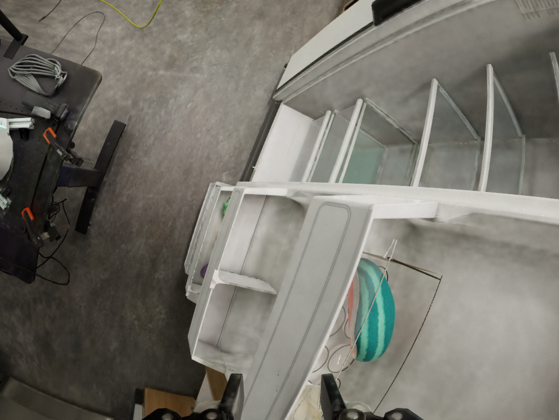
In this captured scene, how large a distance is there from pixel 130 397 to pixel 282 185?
1835mm

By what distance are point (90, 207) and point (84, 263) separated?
35.1 cm

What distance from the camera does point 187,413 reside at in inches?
47.43

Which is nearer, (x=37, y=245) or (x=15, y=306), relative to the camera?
(x=37, y=245)

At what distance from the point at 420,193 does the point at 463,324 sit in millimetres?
188

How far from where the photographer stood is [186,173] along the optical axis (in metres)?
1.321

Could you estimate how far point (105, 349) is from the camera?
119.5cm

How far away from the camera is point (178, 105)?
1258 millimetres

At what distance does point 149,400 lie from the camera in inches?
45.87

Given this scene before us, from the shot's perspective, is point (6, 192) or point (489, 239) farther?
point (6, 192)

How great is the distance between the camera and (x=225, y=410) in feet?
0.291

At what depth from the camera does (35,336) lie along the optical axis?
98.5cm

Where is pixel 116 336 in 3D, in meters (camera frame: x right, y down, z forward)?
(-1.009, 0.780, 1.222)

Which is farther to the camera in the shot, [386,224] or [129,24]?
[129,24]

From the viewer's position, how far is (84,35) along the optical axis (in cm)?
95.9

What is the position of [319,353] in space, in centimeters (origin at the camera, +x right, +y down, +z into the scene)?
(3.1, 10.9, 17.3)

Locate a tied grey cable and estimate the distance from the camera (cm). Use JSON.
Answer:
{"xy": [27, 82], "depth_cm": 37.9}

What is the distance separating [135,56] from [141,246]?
42.70 inches
